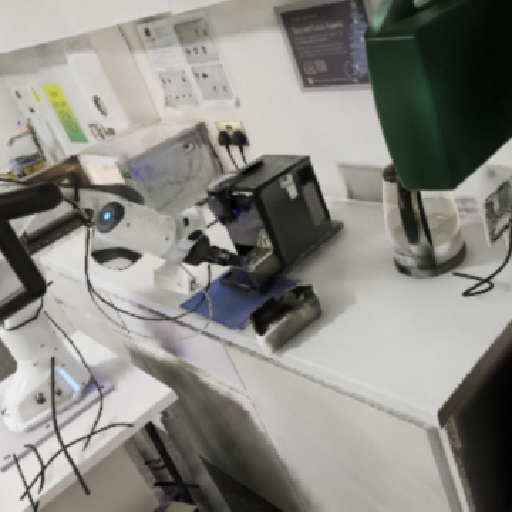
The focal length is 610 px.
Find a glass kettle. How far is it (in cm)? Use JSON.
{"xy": [440, 243], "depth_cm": 128.5}
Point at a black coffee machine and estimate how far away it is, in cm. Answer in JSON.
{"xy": [258, 205], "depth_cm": 140.8}
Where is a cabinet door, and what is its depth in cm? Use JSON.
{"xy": [221, 411], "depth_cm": 173.5}
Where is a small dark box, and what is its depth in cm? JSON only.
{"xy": [283, 320], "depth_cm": 124.6}
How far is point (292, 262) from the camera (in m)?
1.505
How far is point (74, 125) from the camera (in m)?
2.801
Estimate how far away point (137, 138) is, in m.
2.112
